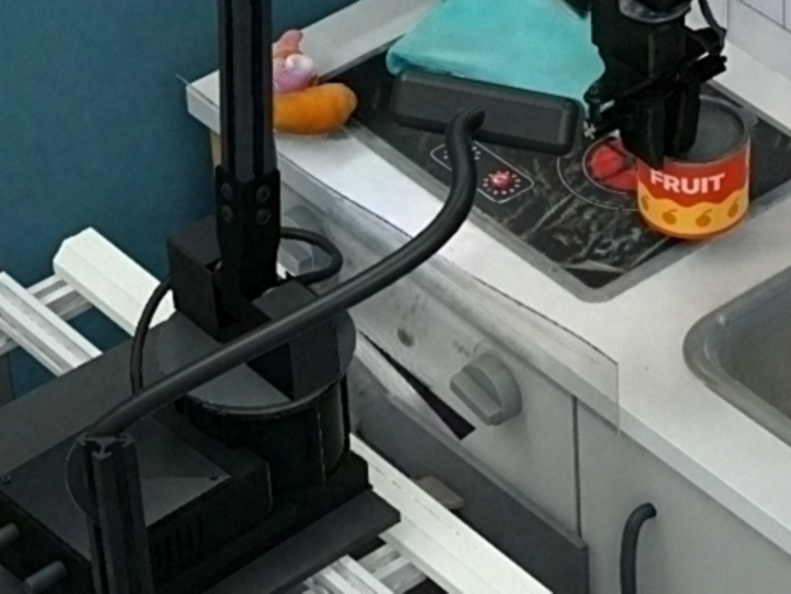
- check: width of the oven knob at <502, 405> < 0.02 metres? Write 1 for yes and 0 for no.
- 0
